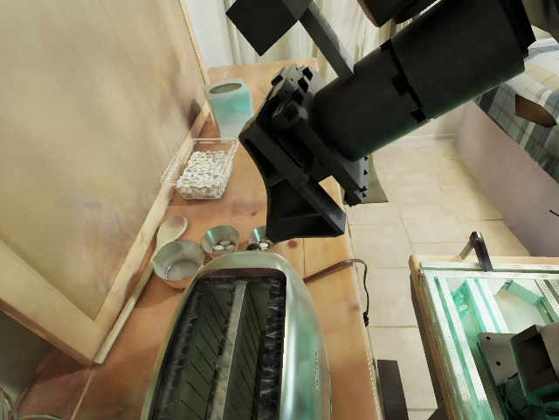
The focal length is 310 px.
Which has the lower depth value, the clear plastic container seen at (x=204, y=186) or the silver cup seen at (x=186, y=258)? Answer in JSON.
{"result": "silver cup"}
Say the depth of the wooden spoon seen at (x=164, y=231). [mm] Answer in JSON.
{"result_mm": 639}
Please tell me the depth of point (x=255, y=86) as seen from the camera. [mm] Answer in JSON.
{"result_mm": 1200}
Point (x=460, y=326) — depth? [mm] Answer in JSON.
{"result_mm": 536}
